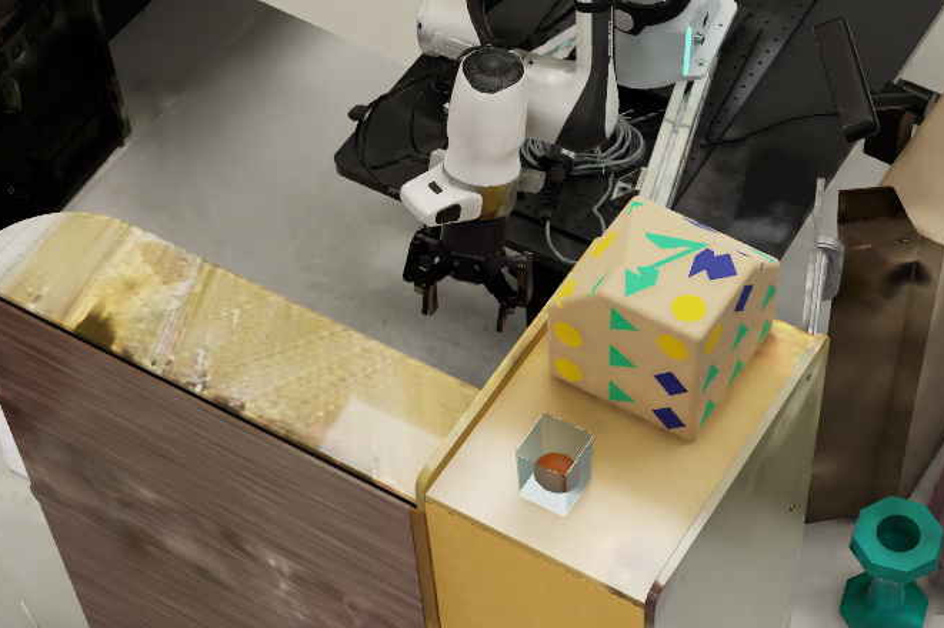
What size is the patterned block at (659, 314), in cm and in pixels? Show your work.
Real size ≈ 20.8 cm
Opposite edges: (616, 405), (703, 224)
Size in pixels = √((703 − 616)² + (405 − 224)²) = 201 px
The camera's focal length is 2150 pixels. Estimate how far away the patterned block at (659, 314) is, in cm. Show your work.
Distance from the camera = focal length × real size ÷ size in pixels = 2150 × 20.8 ÷ 201 = 222.5 cm
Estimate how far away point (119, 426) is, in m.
2.470
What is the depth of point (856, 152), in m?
3.821
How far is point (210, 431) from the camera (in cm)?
234.9
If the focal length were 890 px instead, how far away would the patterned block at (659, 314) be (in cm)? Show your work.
Distance from the camera = focal length × real size ÷ size in pixels = 890 × 20.8 ÷ 201 = 92.1 cm
